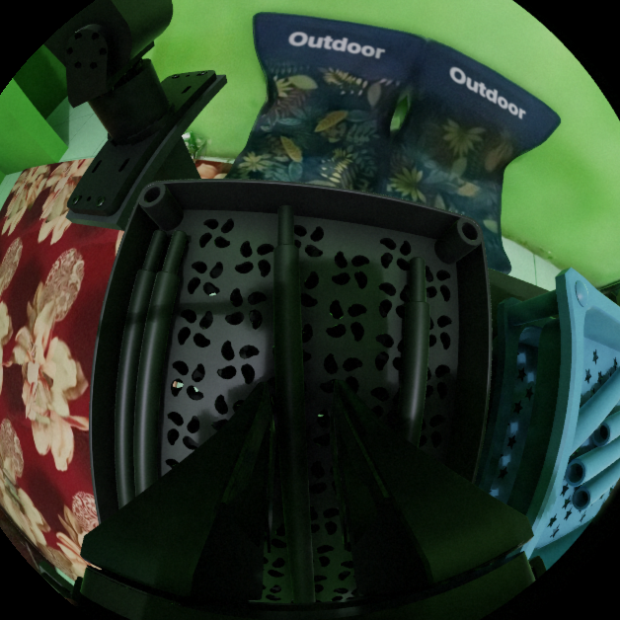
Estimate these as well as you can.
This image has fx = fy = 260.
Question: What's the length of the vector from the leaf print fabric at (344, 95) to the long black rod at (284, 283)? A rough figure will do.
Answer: About 0.58 metres.

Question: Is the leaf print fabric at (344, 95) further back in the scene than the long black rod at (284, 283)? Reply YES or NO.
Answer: YES.

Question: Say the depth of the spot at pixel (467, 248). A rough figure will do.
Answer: About 0.10 metres.

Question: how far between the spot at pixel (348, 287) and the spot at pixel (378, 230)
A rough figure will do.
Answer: About 0.04 metres.

